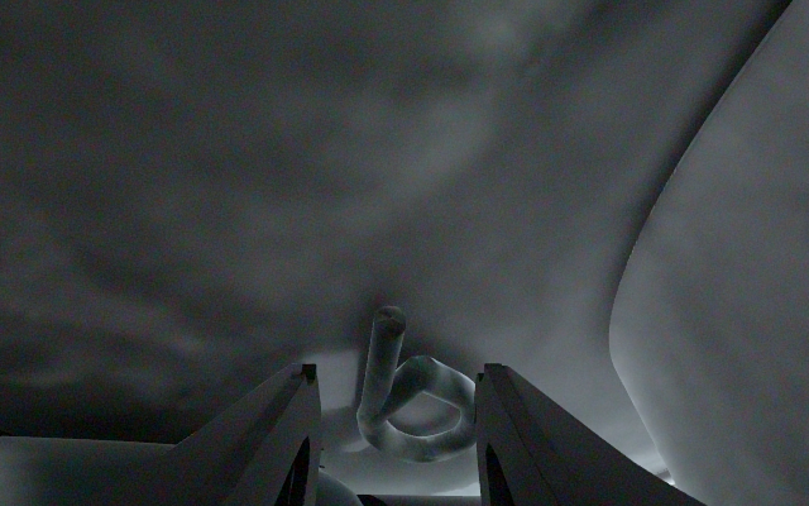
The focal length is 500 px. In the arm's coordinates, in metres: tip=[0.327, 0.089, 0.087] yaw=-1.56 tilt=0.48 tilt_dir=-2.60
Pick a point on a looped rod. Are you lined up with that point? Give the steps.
Looped rod: at (408, 377)
Where the gripper would land: (389, 355)
Error right in the image: about 0.005 m
Error up in the image: about -0.011 m
Image right, in the arm's axes = (cos(yaw), sin(yaw)) = (cos(-1.56), sin(-1.56)) = (0.011, -1.000)
Image up, in the arm's axes = (-sin(yaw), cos(yaw)) = (1.000, 0.011)
Move = error right * image right + error up * image up = 0.005 * (0.011, -1.000) + (-0.011) * (1.000, 0.011) = (-0.011, -0.005) m
Target = tip + move = (0.327, 0.089) + (-0.011, -0.005) = (0.316, 0.084) m
Length of the move = sqrt((-0.011)^2 + (-0.005)^2) = 0.012 m
Lined up (within 0.02 m)? 0.012 < 0.02, so yes
